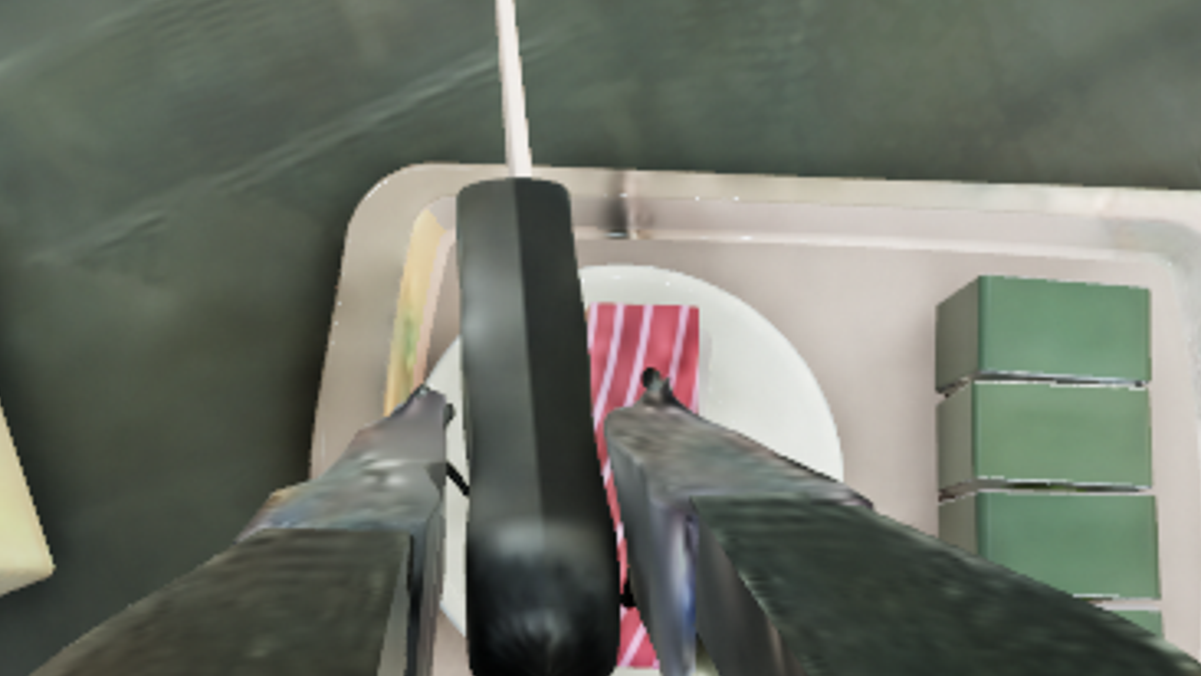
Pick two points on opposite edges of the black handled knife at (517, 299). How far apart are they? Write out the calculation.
True size ≈ 1.2 cm
Edge pixels: (460, 301), (583, 298)
Apparent size = √((583 − 460)² + (301 − 298)²) = 123 px
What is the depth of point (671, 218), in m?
0.389
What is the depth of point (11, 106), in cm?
40.6
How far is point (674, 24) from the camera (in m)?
0.406
